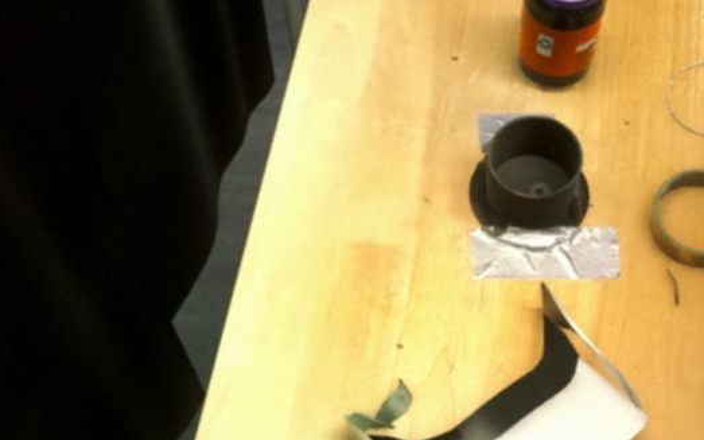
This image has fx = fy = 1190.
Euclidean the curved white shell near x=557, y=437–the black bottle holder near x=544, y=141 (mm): 284
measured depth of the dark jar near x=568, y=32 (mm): 1018
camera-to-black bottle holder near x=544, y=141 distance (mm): 1042
